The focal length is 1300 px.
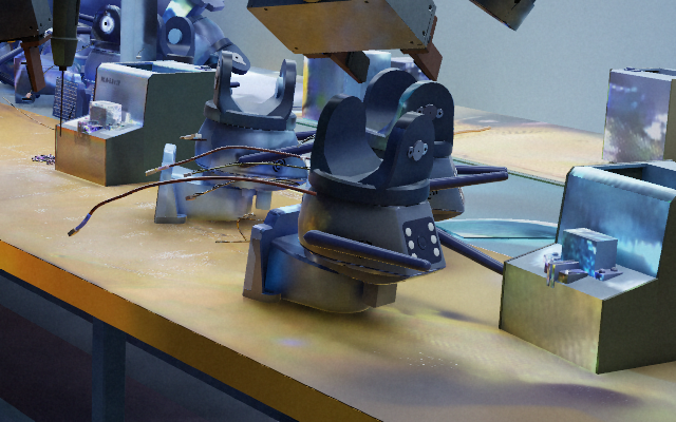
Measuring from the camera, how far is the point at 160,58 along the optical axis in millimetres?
2021

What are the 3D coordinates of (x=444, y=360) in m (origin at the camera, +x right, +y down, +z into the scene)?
(0.084, 0.119, 1.032)

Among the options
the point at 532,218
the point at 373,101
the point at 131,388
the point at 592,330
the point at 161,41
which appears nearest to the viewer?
the point at 592,330

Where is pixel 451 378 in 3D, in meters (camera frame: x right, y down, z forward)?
(0.087, 0.128, 0.991)

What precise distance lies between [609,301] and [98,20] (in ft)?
4.458

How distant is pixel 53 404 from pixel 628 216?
6.726 ft

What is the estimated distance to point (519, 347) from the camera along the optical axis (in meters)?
1.074

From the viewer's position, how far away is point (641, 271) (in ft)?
3.427

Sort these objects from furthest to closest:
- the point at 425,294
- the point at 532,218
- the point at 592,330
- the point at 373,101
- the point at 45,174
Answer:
the point at 45,174, the point at 532,218, the point at 373,101, the point at 425,294, the point at 592,330

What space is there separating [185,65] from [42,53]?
668mm

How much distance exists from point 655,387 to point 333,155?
0.330 metres

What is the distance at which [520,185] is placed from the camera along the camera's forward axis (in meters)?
1.795

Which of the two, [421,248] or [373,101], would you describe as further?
[373,101]

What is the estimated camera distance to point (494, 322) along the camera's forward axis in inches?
44.90

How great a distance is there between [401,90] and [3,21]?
0.557m

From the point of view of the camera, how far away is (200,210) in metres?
1.464

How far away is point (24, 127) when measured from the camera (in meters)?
2.053

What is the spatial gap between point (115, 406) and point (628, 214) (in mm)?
1181

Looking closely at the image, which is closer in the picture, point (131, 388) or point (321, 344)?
point (321, 344)

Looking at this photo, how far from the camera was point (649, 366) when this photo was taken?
1.042 metres

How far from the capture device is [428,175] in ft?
3.689

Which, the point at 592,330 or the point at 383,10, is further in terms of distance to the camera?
the point at 383,10

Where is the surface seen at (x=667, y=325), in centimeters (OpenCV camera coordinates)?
(26.4, 9.2, 104.4)
